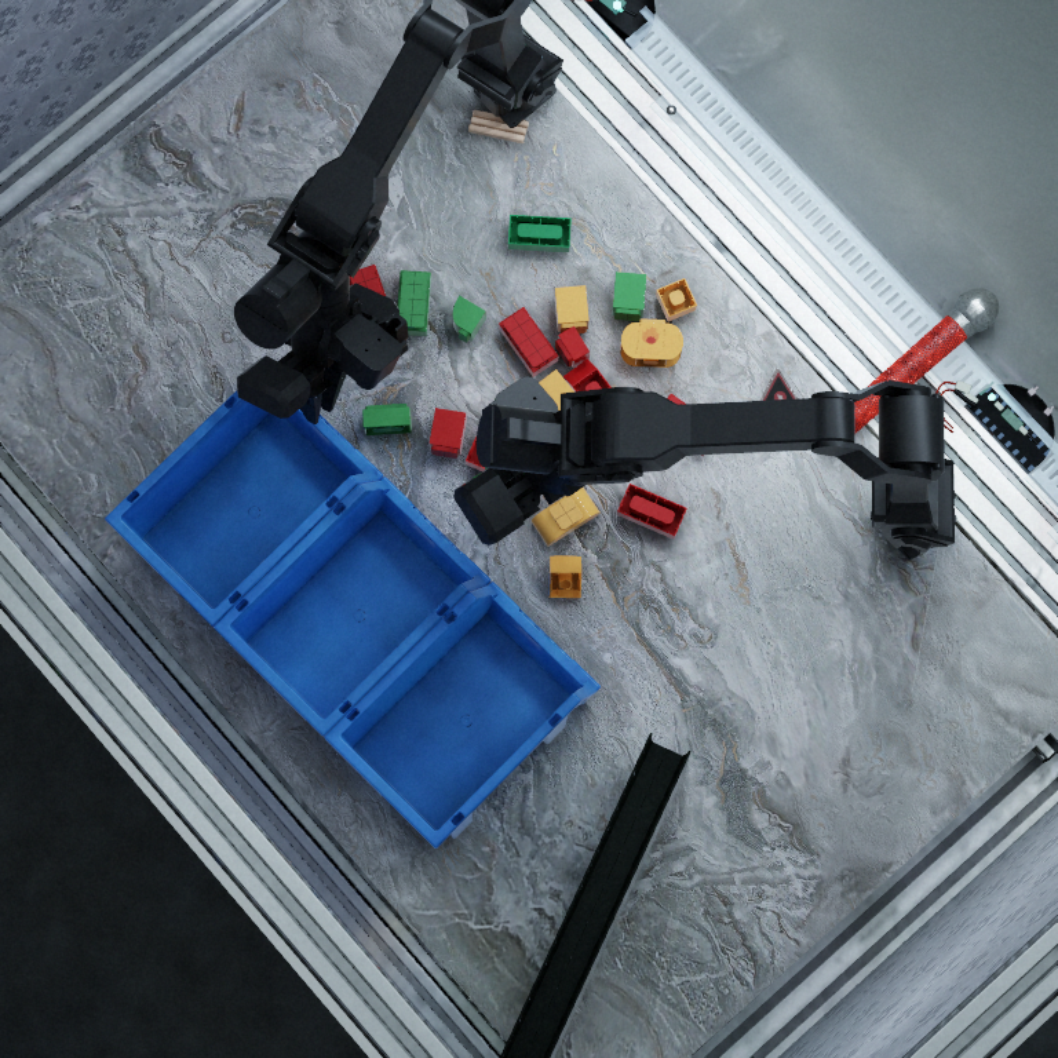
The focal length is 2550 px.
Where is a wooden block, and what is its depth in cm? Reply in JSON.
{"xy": [484, 127], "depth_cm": 267.5}
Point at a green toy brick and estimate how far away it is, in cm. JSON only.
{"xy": [394, 416], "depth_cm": 259.4}
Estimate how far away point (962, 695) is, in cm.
257.6
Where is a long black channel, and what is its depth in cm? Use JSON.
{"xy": [645, 796], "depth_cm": 238.2}
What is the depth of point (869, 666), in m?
2.581
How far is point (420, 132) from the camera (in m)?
2.685
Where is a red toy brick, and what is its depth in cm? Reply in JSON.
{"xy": [529, 336], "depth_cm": 261.8}
